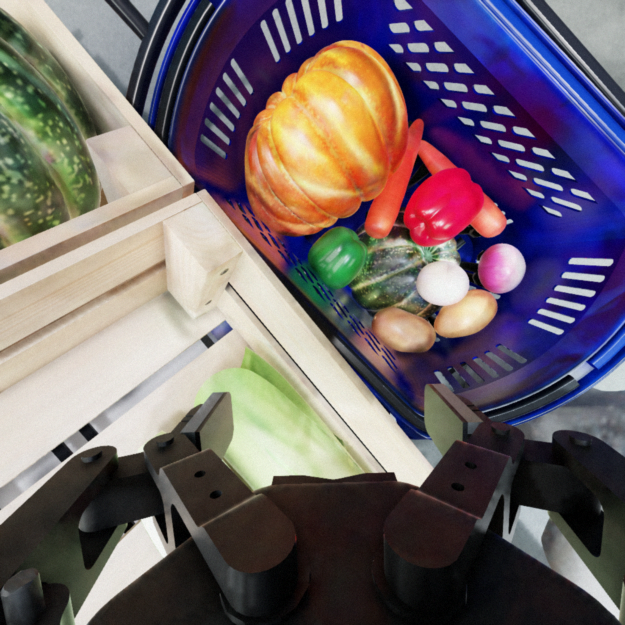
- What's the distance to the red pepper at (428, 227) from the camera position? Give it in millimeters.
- 389 mm
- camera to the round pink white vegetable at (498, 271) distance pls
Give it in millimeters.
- 401 mm
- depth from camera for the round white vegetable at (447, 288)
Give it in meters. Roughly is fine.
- 0.40 m
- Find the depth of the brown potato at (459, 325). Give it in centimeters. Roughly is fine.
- 41 cm
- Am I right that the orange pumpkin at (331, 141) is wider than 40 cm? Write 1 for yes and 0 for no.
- 0
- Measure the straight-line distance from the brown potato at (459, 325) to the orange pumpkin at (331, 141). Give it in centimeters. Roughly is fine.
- 27 cm
